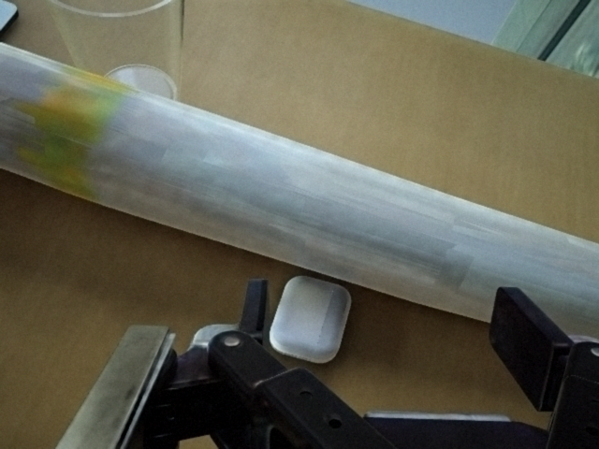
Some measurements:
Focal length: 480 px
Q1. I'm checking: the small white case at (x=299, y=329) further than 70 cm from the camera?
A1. No.

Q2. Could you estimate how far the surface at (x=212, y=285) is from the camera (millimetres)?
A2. 315 mm.

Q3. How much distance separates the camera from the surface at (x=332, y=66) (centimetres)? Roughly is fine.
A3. 42 cm.

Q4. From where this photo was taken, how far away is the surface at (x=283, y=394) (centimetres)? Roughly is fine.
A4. 9 cm.

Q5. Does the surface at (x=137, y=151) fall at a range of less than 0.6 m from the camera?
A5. Yes.

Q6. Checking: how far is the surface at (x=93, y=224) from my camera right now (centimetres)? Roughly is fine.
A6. 32 cm.

